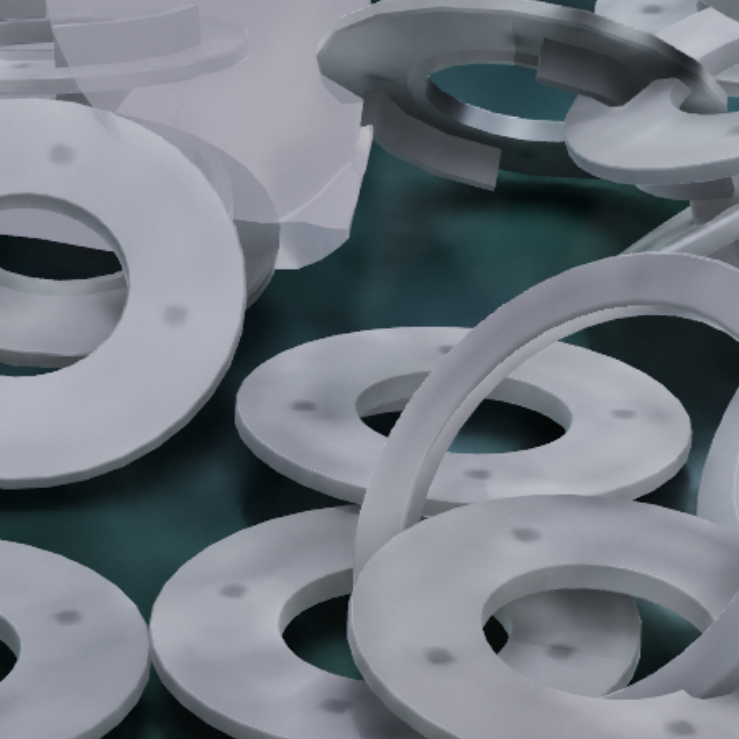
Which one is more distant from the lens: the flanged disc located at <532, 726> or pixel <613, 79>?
Pixel <613, 79>.
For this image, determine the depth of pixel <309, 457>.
50.1 cm.
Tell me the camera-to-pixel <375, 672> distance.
45.4 cm.
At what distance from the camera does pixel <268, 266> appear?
54.2 cm.
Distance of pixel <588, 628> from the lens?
47.7 cm.
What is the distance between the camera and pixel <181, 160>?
53.2 cm.
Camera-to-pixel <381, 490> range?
48.7 cm.
